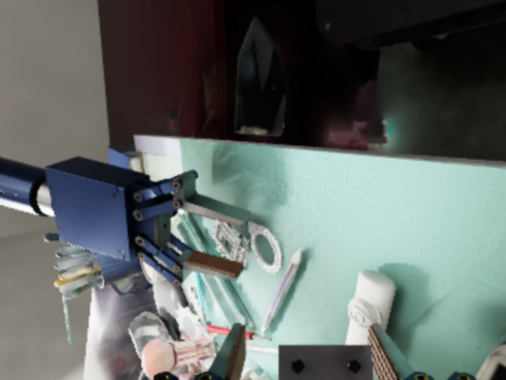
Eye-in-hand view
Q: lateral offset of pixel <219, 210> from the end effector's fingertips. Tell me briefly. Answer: Just about 2.9 inches left.
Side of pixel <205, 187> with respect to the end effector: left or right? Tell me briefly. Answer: My answer: left.
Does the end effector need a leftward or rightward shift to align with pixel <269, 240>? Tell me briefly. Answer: My answer: left.
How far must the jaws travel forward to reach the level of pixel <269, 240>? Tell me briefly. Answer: Around 3.9 inches to go.
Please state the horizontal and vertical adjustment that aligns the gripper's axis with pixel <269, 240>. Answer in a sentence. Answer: The gripper should go 1.1 inches left and 1.5 inches up.
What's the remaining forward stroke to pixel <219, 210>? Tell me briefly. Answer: Close to 3.7 inches.
